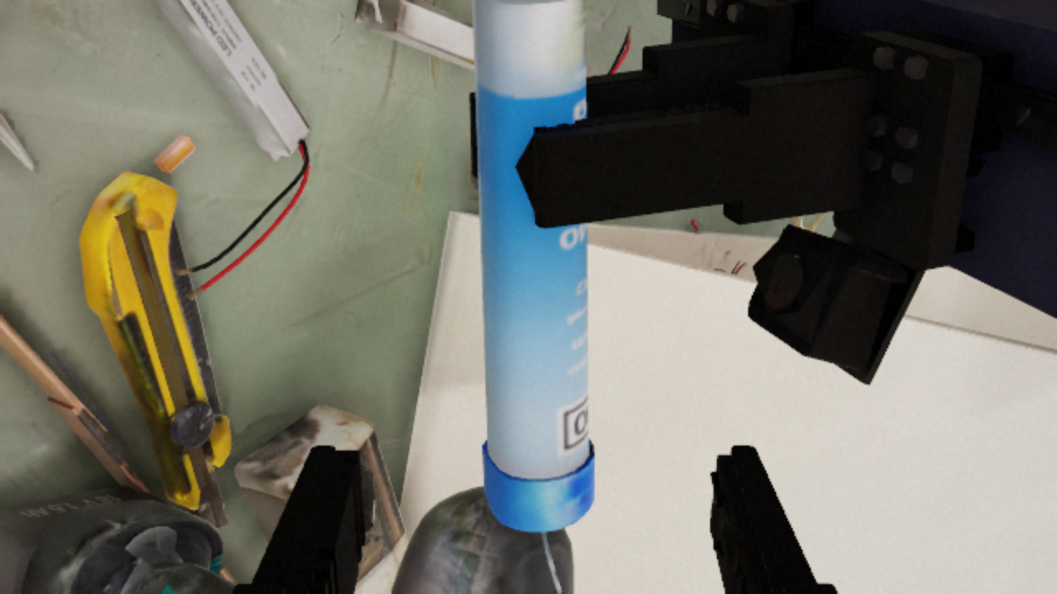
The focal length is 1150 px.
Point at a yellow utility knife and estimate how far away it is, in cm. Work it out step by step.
Pixel: (136, 327)
Opposite edges: (119, 362), (206, 342)
Span in pixels = sqrt((206 - 119)**2 + (362 - 342)**2) = 89 px
True span ~ 3.9 cm
Distance = focal length * true span / span in pixels = 1150 * 3.9 / 89 = 50.4 cm
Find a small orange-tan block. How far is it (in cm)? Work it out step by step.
Pixel: (169, 155)
Opposite edges: (160, 169), (189, 140)
Span in pixels = sqrt((189 - 160)**2 + (169 - 140)**2) = 41 px
True span ~ 1.8 cm
Distance = focal length * true span / span in pixels = 1150 * 1.8 / 41 = 50.5 cm
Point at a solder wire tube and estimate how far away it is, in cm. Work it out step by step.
Pixel: (526, 352)
Opposite edges: (480, 239), (587, 238)
Span in pixels = sqrt((587 - 480)**2 + (239 - 238)**2) = 107 px
True span ~ 2.0 cm
Distance = focal length * true span / span in pixels = 1150 * 2.0 / 107 = 21.5 cm
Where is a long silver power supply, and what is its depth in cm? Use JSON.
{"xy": [208, 27], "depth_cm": 47.2}
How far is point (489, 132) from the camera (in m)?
0.20
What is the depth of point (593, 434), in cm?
62.8
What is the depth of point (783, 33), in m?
0.23
